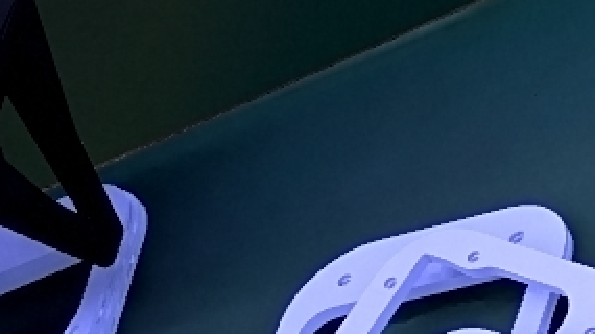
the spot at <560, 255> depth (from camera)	42 inches
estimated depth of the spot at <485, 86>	45 inches
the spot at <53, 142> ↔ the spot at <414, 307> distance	5 inches
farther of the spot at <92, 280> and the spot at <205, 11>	the spot at <205, 11>
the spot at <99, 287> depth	47 inches
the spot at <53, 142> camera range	46 inches
